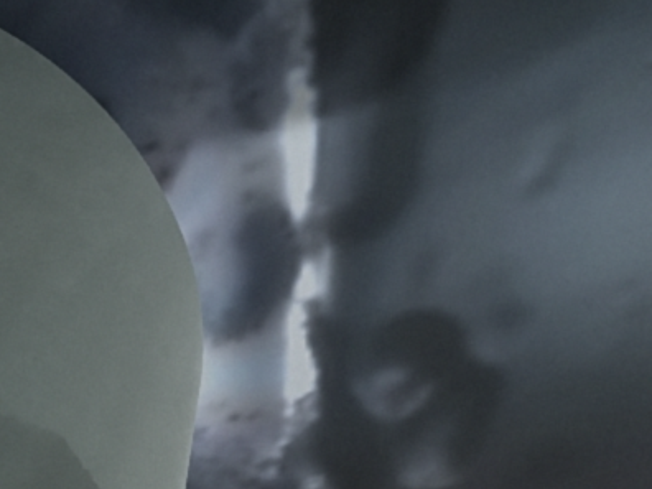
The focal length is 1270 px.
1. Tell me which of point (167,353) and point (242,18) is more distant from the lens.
point (242,18)
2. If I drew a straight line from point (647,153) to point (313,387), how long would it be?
approximately 76 mm
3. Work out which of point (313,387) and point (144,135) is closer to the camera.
point (144,135)
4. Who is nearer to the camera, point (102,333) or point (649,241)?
point (102,333)
